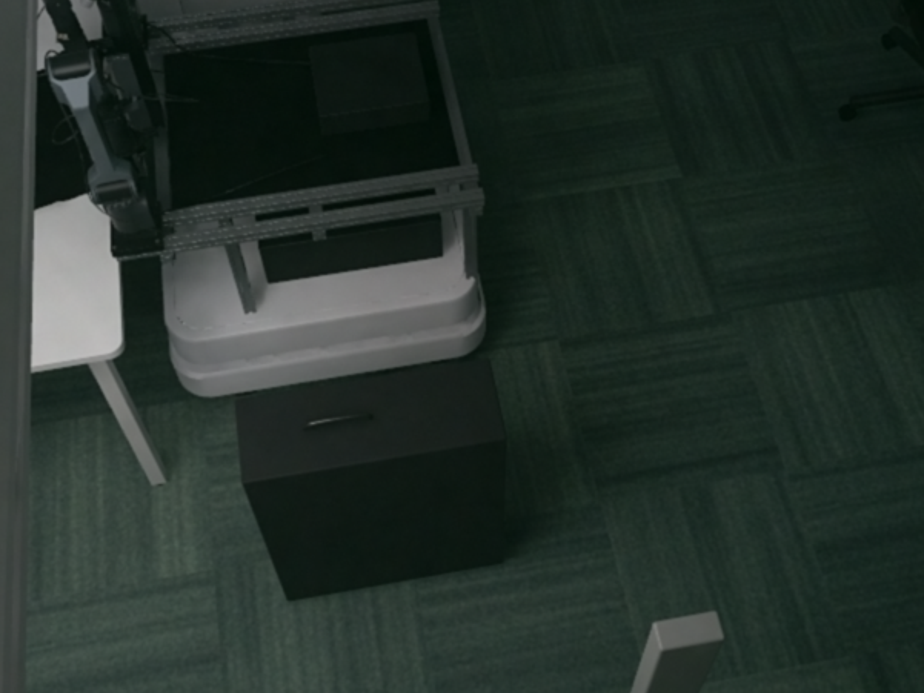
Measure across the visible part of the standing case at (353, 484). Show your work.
Real size ≈ 54.5 cm
Endpoints: (249, 502), (505, 460)
Apparent size = √((505 − 249)² + (502 − 460)²) = 259 px
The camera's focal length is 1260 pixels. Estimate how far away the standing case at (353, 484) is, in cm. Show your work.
Depth = focal length × real size / apparent size = 1260 × 54.5 / 259 = 265.1 cm
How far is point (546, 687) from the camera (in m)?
2.991
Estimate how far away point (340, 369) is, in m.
3.357
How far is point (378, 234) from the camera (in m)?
3.137
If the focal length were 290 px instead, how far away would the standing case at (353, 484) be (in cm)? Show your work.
Depth = focal length × real size / apparent size = 290 × 54.5 / 259 = 61.0 cm
